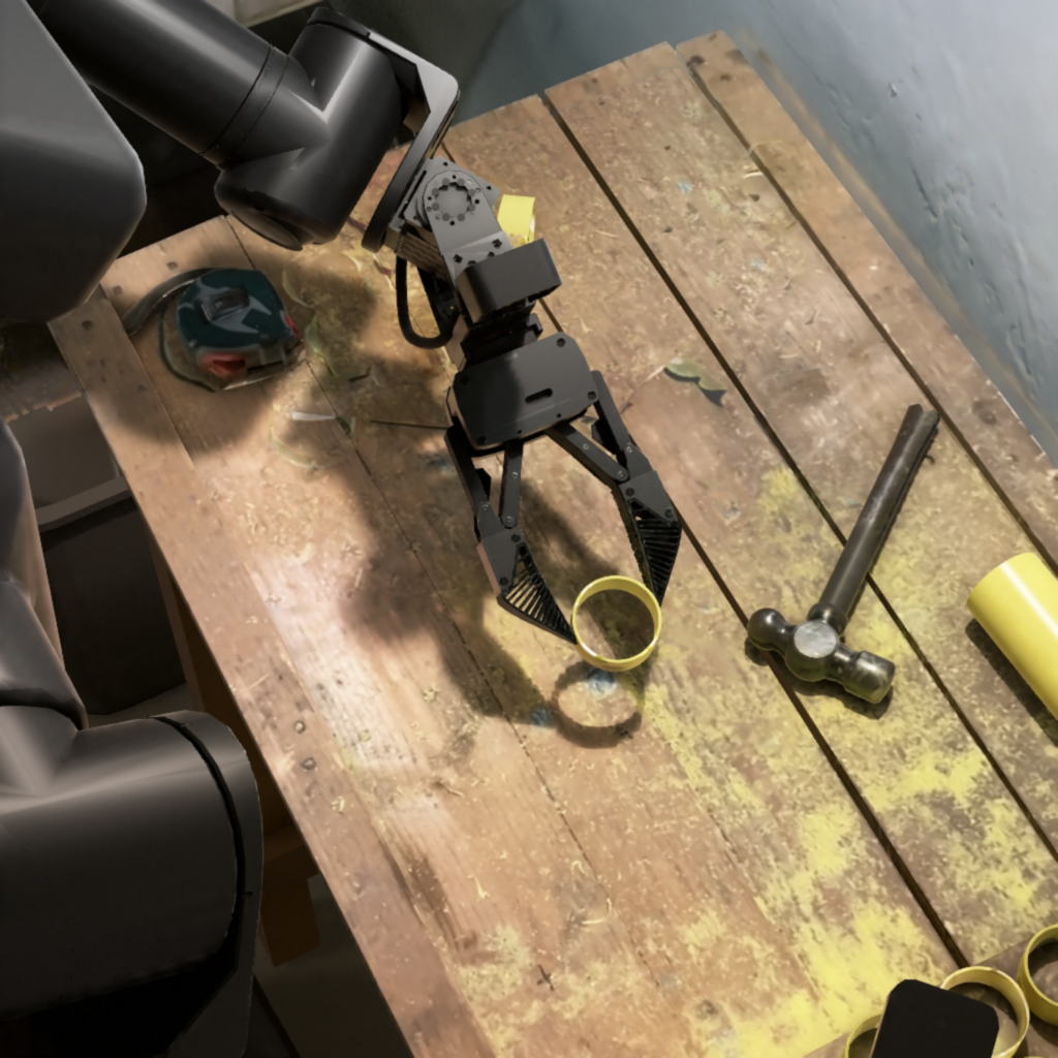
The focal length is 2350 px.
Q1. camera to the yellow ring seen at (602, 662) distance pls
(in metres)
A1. 1.34 m.

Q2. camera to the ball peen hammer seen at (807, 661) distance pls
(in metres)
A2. 1.38 m.

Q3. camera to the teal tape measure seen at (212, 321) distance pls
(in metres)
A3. 1.50 m.

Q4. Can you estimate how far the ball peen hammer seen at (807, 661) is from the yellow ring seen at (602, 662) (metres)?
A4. 0.13 m.

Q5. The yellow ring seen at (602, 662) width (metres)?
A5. 0.05 m.

